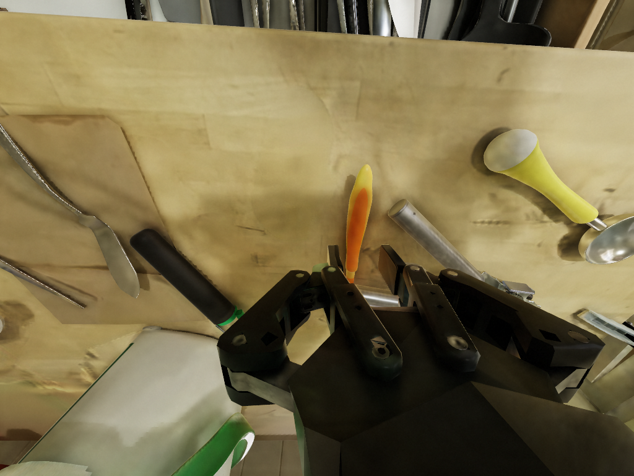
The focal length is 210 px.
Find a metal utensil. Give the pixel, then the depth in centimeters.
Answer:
(117, 255), 18.7 centimeters

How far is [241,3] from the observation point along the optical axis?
242 mm

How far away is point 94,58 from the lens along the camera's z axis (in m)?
0.13

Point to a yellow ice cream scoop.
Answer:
(526, 163)

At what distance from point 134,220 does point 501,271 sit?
0.35m

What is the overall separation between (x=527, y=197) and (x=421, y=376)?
7.76 inches

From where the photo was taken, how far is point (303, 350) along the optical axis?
0.29m

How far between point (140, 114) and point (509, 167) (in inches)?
9.75

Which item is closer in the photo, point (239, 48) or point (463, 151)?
point (239, 48)

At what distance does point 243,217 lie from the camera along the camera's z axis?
0.601 ft

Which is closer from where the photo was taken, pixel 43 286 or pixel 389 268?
pixel 389 268

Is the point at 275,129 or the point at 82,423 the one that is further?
the point at 82,423

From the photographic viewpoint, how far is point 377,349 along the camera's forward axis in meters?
0.07

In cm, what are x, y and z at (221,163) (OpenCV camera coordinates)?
(-7.1, -5.6, 15.9)

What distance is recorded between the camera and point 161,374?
0.21 meters

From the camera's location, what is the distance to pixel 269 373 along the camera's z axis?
0.07 meters

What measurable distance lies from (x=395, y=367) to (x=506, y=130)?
0.596 ft

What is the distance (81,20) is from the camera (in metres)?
0.12

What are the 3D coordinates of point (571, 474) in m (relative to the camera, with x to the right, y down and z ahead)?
(0.033, 0.030, 0.027)
